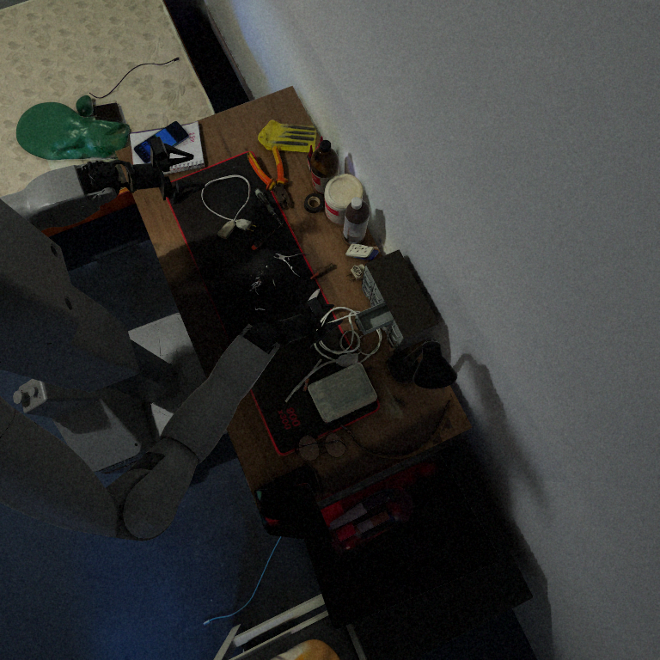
When the black desk lamp near column 429, row 365 and the green plastic bag near column 99, row 140 are compared by distance to the camera, the closer is the black desk lamp.
The distance from the camera to the spot at pixel column 40, row 62 is 1.93 m.
Of the two, the spot at pixel column 77, row 496 and the spot at pixel column 345, row 351, the one nearest the camera is the spot at pixel column 77, row 496.
Of the spot at pixel column 432, row 375 and the spot at pixel column 229, row 124, the lower depth value goes to the spot at pixel column 432, row 375.
The distance from the camera to the spot at pixel column 233, row 205 is 1.46 m.
The spot at pixel column 301, row 212 is at a depth of 1.46 m.
